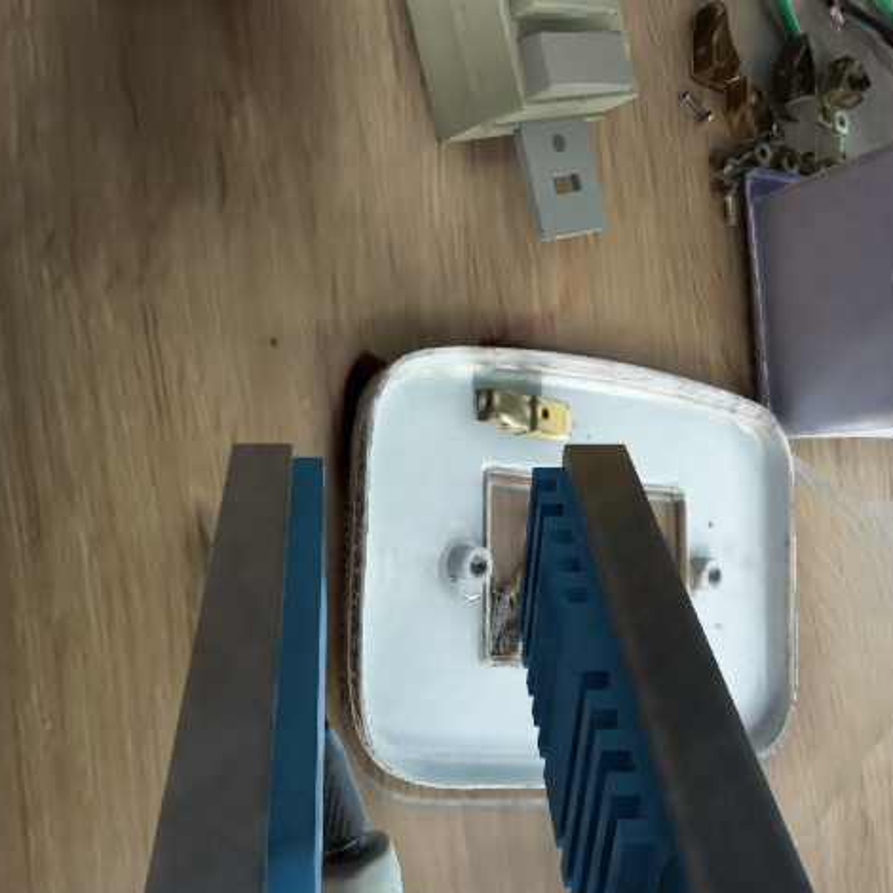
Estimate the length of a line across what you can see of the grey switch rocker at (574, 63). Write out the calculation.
Physical size ~ 1.2 cm
Opposite edges: (571, 30), (578, 94)
Size in the image = sqrt((578 - 571)**2 + (94 - 30)**2) = 64 px
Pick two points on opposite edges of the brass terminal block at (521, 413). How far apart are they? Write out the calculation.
Physical size ~ 2.1 cm
Opposite edges: (477, 404), (569, 424)
Size in the image = sqrt((569 - 477)**2 + (424 - 404)**2) = 94 px
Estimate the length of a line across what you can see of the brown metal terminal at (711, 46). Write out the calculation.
Physical size ~ 2.0 cm
Opposite edges: (702, 8), (721, 83)
Size in the image = sqrt((721 - 702)**2 + (83 - 8)**2) = 77 px
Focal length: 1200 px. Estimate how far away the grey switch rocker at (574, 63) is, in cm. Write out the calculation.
Distance = focal length * physical size / size in the image = 1200 * 1.2 / 64 = 22.5 cm
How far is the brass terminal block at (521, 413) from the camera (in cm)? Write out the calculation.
Distance = focal length * physical size / size in the image = 1200 * 2.1 / 94 = 26.8 cm
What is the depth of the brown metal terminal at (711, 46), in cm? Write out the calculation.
Distance = focal length * physical size / size in the image = 1200 * 2.0 / 77 = 31.2 cm
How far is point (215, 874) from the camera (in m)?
0.073
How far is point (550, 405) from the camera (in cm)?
25.3
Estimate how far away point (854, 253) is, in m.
0.279
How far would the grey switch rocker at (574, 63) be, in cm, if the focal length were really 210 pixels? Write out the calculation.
Distance = focal length * physical size / size in the image = 210 * 1.2 / 64 = 3.9 cm
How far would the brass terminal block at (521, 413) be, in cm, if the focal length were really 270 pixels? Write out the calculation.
Distance = focal length * physical size / size in the image = 270 * 2.1 / 94 = 6.0 cm
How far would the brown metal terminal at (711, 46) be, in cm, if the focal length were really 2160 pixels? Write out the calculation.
Distance = focal length * physical size / size in the image = 2160 * 2.0 / 77 = 56.1 cm
